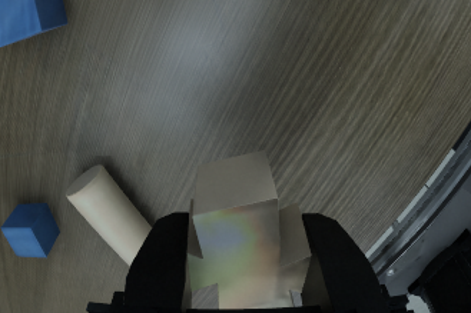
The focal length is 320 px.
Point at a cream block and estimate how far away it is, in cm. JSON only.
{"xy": [242, 260], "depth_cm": 10.0}
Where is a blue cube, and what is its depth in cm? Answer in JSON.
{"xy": [27, 233], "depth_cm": 19.4}
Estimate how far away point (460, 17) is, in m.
0.140
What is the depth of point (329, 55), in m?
0.161
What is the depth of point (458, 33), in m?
0.146
